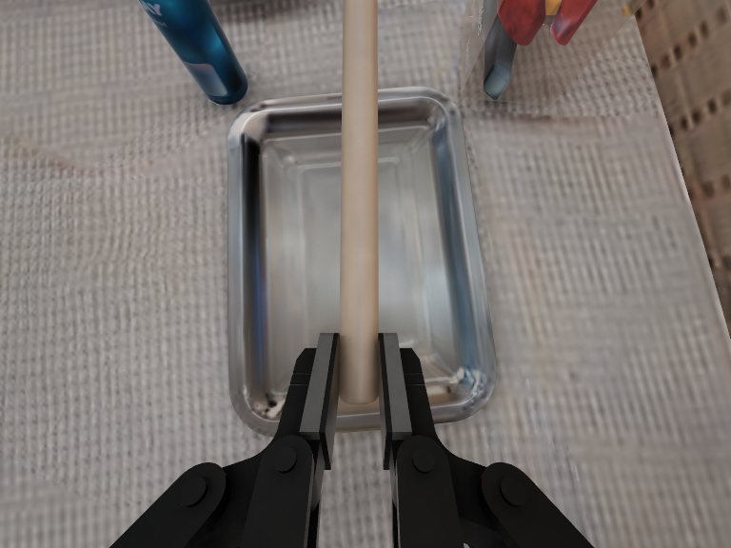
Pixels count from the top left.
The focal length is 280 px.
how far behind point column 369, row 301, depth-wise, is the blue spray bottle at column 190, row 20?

The depth gap between point column 369, row 301 and the farther blue spray bottle at column 190, row 20 is 7 centimetres.

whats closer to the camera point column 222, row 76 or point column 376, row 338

Comparing point column 222, row 76 with point column 376, row 338, the nearer to the camera is point column 376, row 338.

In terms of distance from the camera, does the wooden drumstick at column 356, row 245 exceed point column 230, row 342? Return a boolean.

False

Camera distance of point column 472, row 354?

In camera coordinates, point column 472, row 354 has a depth of 20 centimetres.

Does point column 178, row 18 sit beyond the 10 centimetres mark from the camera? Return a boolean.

True

